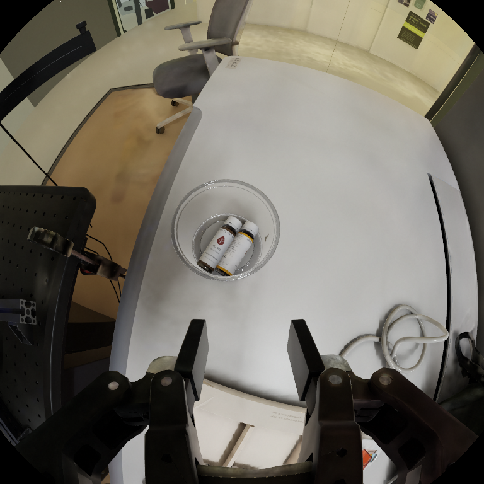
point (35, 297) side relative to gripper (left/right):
left
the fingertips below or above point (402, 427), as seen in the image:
above
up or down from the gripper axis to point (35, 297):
down
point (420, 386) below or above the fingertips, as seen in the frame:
below
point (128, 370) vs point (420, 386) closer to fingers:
point (128, 370)
